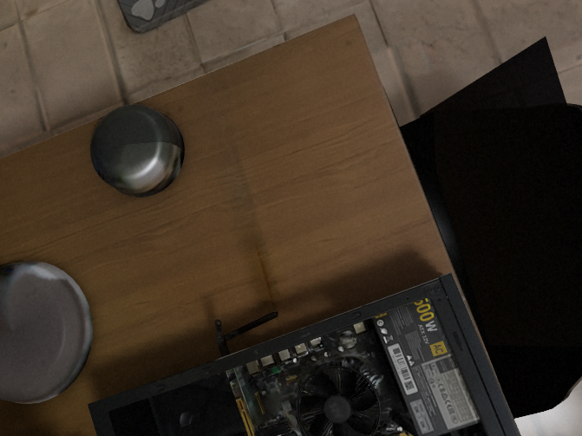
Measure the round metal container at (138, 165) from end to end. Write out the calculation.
Real size ~ 12.5 cm
Endpoints: (95, 130), (179, 171)
Size in pixels = sqrt((179 - 95)**2 + (171 - 130)**2) = 93 px
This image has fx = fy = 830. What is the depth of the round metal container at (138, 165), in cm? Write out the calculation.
Distance = focal length * real size / size in pixels = 830 * 12.5 / 93 = 111.6 cm
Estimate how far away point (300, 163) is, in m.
1.077
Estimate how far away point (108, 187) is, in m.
1.150
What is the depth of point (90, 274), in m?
1.139
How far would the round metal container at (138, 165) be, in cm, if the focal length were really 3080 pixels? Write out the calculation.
Distance = focal length * real size / size in pixels = 3080 * 12.5 / 93 = 414.0 cm
